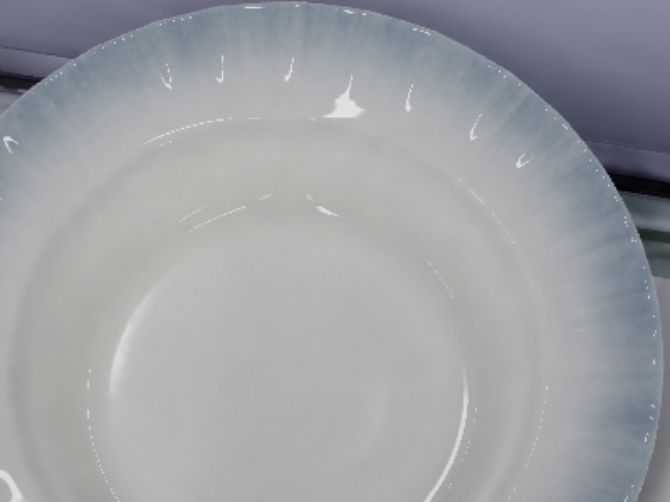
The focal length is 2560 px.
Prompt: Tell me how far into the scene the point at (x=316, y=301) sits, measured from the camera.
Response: around 73.2 cm

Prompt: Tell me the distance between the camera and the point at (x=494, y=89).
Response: around 71.4 cm

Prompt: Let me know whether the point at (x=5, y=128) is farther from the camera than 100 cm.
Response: nope

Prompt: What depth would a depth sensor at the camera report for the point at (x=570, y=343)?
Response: around 69.3 cm

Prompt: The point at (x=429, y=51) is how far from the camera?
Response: around 71.9 cm

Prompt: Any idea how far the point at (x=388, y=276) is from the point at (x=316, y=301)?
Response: around 2.2 cm

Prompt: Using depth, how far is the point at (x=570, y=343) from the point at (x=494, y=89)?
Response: around 7.6 cm

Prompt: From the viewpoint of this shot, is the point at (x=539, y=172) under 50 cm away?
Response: nope

